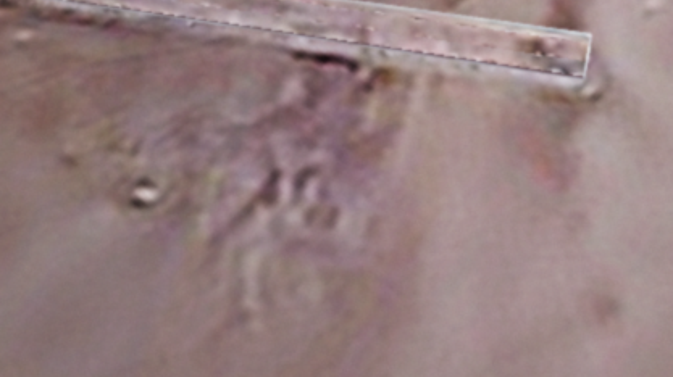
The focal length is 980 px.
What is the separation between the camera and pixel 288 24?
0.455m

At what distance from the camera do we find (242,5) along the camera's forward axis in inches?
18.05

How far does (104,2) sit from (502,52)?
196 mm

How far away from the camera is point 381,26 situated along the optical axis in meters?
0.440

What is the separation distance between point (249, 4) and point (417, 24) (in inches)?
3.17

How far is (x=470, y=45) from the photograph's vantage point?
0.430 meters

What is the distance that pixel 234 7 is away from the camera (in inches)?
18.09

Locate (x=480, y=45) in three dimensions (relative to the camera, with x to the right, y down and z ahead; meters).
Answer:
(0.063, -0.063, 0.428)

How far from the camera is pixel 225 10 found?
0.461 metres

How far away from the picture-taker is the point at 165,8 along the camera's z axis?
47.2cm

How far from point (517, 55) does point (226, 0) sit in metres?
0.138

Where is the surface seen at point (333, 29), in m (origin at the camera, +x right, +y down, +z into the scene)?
(-0.001, -0.073, 0.448)

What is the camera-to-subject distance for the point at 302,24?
45.2 centimetres

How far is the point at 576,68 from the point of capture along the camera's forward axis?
419mm

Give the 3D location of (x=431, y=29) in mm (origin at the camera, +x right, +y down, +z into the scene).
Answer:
(42, -71, 434)
